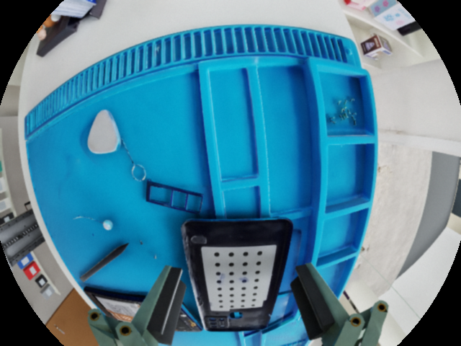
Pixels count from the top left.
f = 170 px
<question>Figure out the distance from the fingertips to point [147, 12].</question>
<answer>8.3in</answer>
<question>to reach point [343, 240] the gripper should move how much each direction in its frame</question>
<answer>Right: 3.7in; up: 0.4in; forward: 0.3in</answer>
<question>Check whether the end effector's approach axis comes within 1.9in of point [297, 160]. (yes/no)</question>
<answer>No</answer>
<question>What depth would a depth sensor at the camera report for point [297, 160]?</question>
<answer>3.9in</answer>
